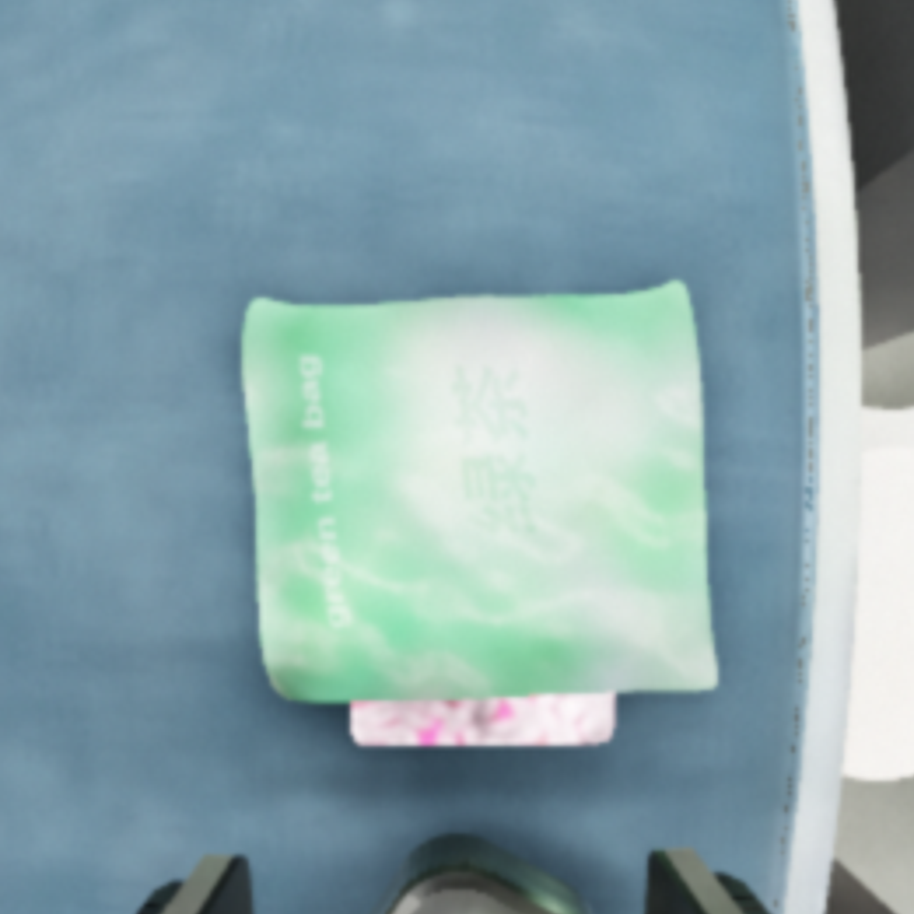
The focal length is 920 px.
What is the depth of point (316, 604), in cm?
18.8
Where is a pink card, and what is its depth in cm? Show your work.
Pixel: (488, 723)
Endpoints: (353, 719), (611, 719)
Size in pixels = 611 - 353 = 258 px
Physical size ≈ 5.6 cm
Depth = focal length * physical size / size in pixels = 920 * 5.6 / 258 = 20.0 cm
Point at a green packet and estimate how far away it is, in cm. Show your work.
Pixel: (467, 464)
Endpoints: (256, 504), (703, 483)
Size in pixels = sqrt((703 - 256)^2 + (504 - 483)^2) = 447 px
Physical size ≈ 9.4 cm
Depth = focal length * physical size / size in pixels = 920 * 9.4 / 447 = 19.3 cm
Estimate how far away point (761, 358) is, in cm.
19.2
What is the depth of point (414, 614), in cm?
18.8
